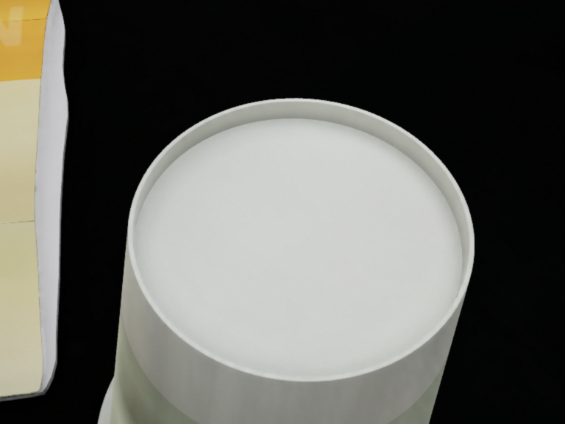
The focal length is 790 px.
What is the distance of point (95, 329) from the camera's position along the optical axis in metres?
0.192

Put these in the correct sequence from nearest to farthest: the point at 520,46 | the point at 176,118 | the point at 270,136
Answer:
the point at 270,136
the point at 176,118
the point at 520,46

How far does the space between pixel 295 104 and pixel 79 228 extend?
0.093 m

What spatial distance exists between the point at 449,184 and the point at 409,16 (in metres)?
0.150

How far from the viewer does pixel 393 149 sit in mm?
138

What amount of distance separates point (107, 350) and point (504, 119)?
0.442 ft

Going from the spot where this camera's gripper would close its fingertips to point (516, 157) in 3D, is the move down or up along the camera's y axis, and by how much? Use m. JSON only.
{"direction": "up", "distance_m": 0.026}

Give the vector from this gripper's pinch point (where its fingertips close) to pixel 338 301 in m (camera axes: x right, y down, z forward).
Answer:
(0.007, 0.003, 0.021)

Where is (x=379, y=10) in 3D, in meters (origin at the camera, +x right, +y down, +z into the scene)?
(0.033, -0.068, 0.267)

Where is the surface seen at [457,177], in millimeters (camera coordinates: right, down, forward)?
(50, -10, 225)

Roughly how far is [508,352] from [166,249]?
0.104m

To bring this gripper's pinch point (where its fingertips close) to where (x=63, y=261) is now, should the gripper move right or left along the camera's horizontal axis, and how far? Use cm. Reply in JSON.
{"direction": "left", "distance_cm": 5.8}

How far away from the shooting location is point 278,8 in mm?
267

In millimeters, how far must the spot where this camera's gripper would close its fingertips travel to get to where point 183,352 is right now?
23

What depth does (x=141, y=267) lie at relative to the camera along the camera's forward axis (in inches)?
4.81

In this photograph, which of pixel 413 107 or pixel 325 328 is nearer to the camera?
pixel 325 328

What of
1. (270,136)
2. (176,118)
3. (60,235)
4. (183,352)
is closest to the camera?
(183,352)

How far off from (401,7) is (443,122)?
0.053 meters

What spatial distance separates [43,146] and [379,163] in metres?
0.120

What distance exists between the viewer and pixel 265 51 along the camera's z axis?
0.832 ft

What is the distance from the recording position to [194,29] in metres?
0.259

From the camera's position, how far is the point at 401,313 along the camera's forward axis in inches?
4.68

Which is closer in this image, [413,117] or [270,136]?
[270,136]

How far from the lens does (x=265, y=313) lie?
0.118 m

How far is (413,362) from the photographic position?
113 mm

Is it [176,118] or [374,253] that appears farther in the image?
[176,118]

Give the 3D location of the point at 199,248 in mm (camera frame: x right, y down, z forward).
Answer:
(-13, 6, 125)
